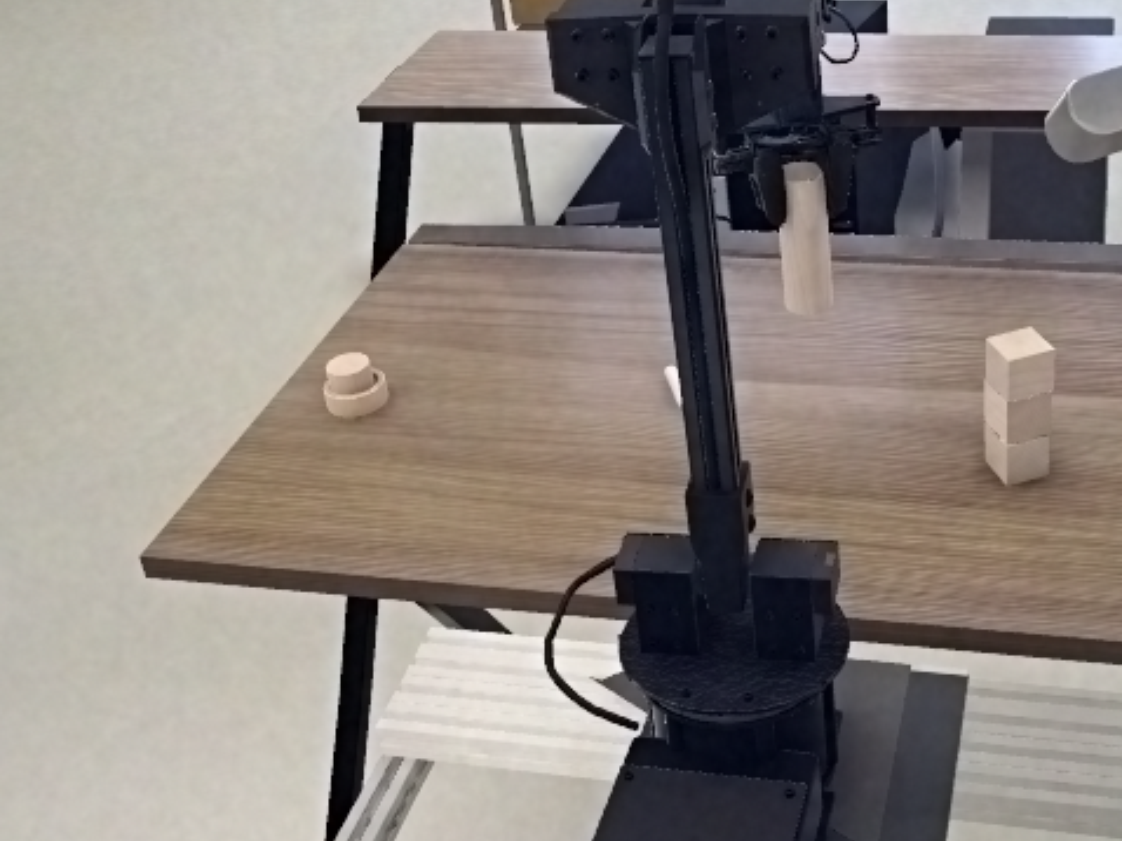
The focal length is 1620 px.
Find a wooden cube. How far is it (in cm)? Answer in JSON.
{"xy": [1024, 374], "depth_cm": 94.3}
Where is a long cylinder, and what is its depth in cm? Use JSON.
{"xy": [813, 271], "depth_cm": 97.8}
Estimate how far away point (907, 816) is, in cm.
75.7
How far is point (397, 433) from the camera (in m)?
1.08
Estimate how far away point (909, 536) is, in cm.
94.2
